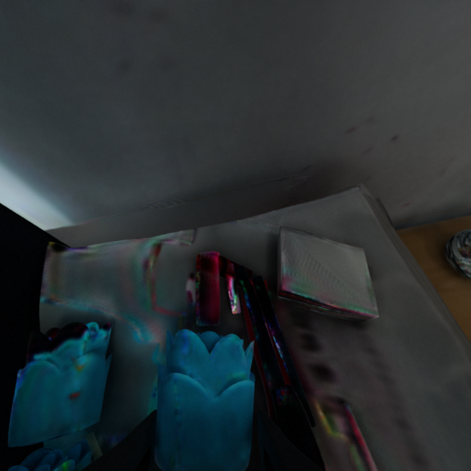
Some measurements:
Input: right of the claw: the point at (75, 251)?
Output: No
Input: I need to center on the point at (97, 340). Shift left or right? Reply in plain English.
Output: The point at (97, 340) lies to the gripper's left.
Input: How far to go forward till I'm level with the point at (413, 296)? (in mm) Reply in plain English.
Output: To be level with the point at (413, 296), the gripper must still advance 37mm.
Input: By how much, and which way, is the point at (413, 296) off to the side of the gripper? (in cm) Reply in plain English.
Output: The lateral move that lines the hand up with the point at (413, 296) is 14.0cm right.
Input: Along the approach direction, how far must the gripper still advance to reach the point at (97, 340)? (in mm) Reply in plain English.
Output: For the fingertips to be even with the point at (97, 340), the arm must advance 24mm.
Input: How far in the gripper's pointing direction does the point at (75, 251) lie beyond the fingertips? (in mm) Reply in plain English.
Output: Counting only the direction the gripper points, the point at (75, 251) is ahead of the jaw tips by 82mm.
